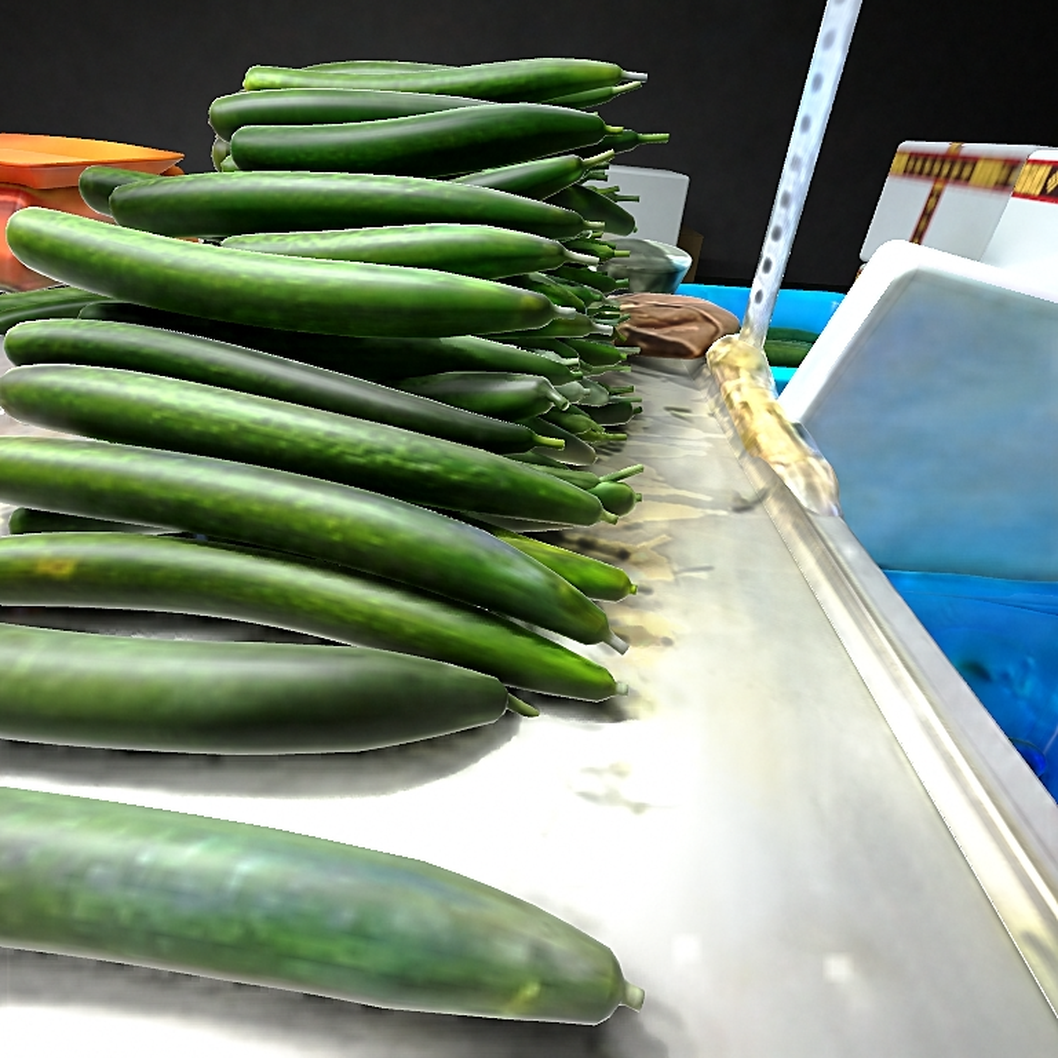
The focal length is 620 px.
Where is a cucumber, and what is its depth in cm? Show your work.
Pixel: (194, 717)
Edge pixels: (264, 754), (271, 643)
Apparent size = sqrt((271 - 264)^2 + (754 - 643)^2) = 111 px
Actual size: about 3.6 cm
Depth = focal length * actual size / apparent size = 620 * 3.6 / 111 = 20.1 cm
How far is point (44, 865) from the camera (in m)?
0.148
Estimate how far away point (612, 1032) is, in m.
0.158
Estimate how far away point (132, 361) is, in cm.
28.7
